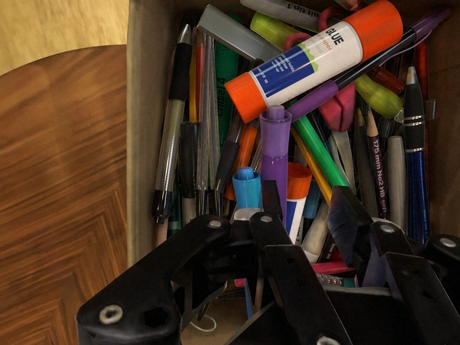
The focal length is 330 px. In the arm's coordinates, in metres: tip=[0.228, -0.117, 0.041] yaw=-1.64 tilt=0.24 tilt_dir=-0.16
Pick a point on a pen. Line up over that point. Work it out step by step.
Pen: at (416, 27)
Going straight down, the gripper lands at: (287, 184)
Offset right in the image ≈ 0.072 m
Offset up in the image ≈ 0.103 m
Image right, in the arm's axes = (cos(yaw), sin(yaw)) = (cos(-1.64), sin(-1.64)) = (-0.069, -0.998)
Image up, in the arm's axes = (-sin(yaw), cos(yaw)) = (0.998, -0.069)
Move = offset right × image right + offset up × image up = 0.072 × (-0.069, -0.998) + 0.103 × (0.998, -0.069) = (0.098, -0.079) m
Goal = tip + move = (0.228, -0.117) + (0.098, -0.079) = (0.326, -0.196) m
Length of the move = √(0.098² + (-0.079)²) = 0.126 m
Already lined up (within 0.02 m)? 0.126 ≥ 0.02, so no
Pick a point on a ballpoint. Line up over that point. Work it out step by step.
Ballpoint: at (417, 202)
Going straight down, the gripper lands at: (287, 184)
Offset right in the image ≈ 0.086 m
Offset up in the image ≈ -0.005 m
Image right, in the arm's axes = (cos(yaw), sin(yaw)) = (cos(-1.64), sin(-1.64)) = (-0.069, -0.998)
Image up, in the arm's axes = (-sin(yaw), cos(yaw)) = (0.998, -0.069)
Move = offset right × image right + offset up × image up = 0.086 × (-0.069, -0.998) + (-0.005) × (0.998, -0.069) = (-0.011, -0.085) m
Goal = tip + move = (0.228, -0.117) + (-0.011, -0.085) = (0.217, -0.202) m
Length of the move = √((-0.011)² + (-0.085)²) = 0.086 m
Already lined up (within 0.02 m)? 0.086 ≥ 0.02, so no
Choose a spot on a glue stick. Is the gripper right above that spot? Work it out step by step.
Glue stick: at (342, 45)
Going straight down, the gripper lands at: (287, 184)
Offset right in the image ≈ 0.021 m
Offset up in the image ≈ 0.083 m
Image right, in the arm's axes = (cos(yaw), sin(yaw)) = (cos(-1.64), sin(-1.64)) = (-0.069, -0.998)
Image up, in the arm's axes = (-sin(yaw), cos(yaw)) = (0.998, -0.069)
Move = offset right × image right + offset up × image up = 0.021 × (-0.069, -0.998) + 0.083 × (0.998, -0.069) = (0.081, -0.027) m
Goal = tip + move = (0.228, -0.117) + (0.081, -0.027) = (0.309, -0.144) m
Length of the move = √(0.081² + (-0.027)²) = 0.085 m
Lined up (within 0.02 m)? 0.085 ≥ 0.02, so no
